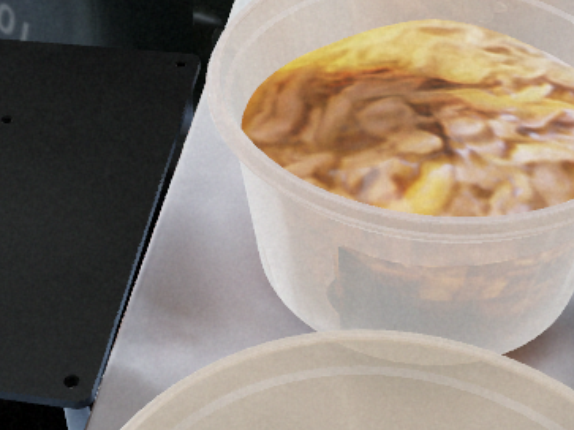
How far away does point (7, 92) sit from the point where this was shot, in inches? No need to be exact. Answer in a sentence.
Point (7, 92) has a depth from the camera of 46 in.

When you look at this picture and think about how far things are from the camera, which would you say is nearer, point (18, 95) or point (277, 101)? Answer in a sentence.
Checking point (18, 95) against point (277, 101), the one with less depth is point (277, 101).

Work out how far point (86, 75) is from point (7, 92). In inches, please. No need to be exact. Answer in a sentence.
The distance of point (86, 75) from point (7, 92) is about 3 in.

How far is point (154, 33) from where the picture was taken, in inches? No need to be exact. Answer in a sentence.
Along the camera's viewing axis, point (154, 33) is 58 in out.

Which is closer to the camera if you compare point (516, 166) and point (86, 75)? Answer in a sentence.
Comparing point (516, 166) with point (86, 75), the nearer to the camera is point (516, 166).

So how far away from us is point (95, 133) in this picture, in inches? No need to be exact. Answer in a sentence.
The range from the camera to point (95, 133) is 44 in.

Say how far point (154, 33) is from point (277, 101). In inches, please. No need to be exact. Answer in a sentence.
The 3D distance between point (154, 33) and point (277, 101) comes to 44 in.

